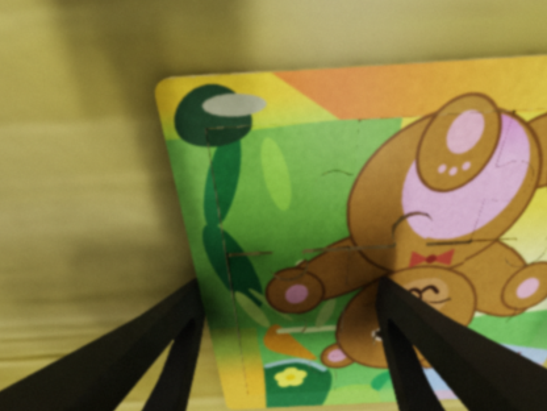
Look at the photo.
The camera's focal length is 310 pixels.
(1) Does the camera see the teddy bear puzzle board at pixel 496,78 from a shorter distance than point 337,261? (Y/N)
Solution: Y
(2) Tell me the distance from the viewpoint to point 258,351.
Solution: 12.6 cm
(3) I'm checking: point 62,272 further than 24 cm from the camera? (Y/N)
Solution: N
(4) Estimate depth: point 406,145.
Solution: 8.6 cm
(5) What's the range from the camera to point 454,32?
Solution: 7.9 cm
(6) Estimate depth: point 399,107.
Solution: 8.2 cm
